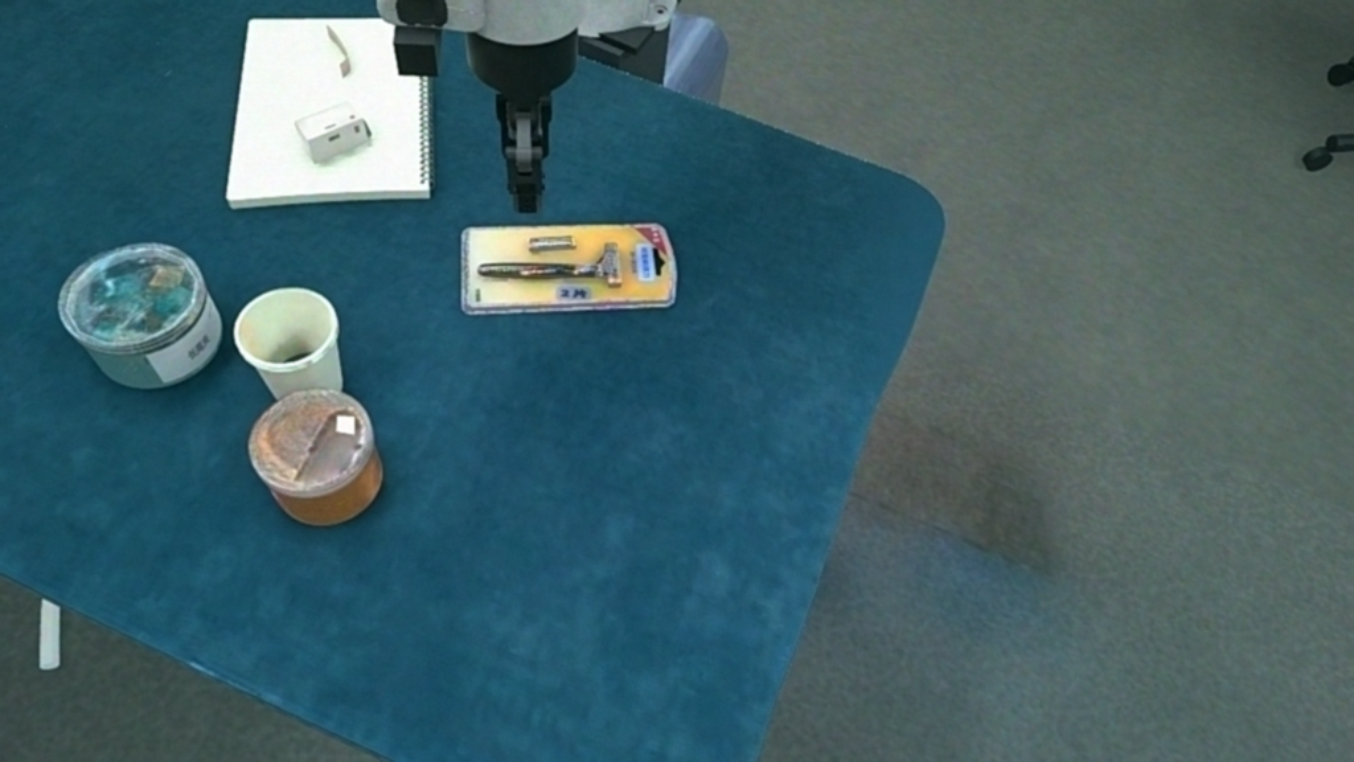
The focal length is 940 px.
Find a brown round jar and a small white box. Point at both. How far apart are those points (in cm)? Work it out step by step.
Brown round jar: pixel (362, 491), depth ≈ 70.7 cm
Small white box: pixel (339, 136), depth ≈ 89.1 cm
Offset in the image plane ≈ 32.5 cm
Depth offset = 89.1 − 70.7 = 18.4 cm
Total distance = √(offset in the image plane² + depth offset²) = √(32.5² + 18.4²) = 37.3 cm
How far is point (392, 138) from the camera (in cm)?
92.7
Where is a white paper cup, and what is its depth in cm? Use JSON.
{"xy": [278, 347], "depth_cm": 76.4}
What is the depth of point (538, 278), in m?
0.854
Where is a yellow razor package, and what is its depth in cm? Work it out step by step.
Location: (618, 281)
Edge pixels: (461, 271), (675, 264)
Size in pixels = √((675 − 461)² + (271 − 264)²) = 214 px
Real size ≈ 19.7 cm
Depth = focal length × real size / size in pixels = 940 × 19.7 / 214 = 86.5 cm
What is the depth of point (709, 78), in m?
1.615
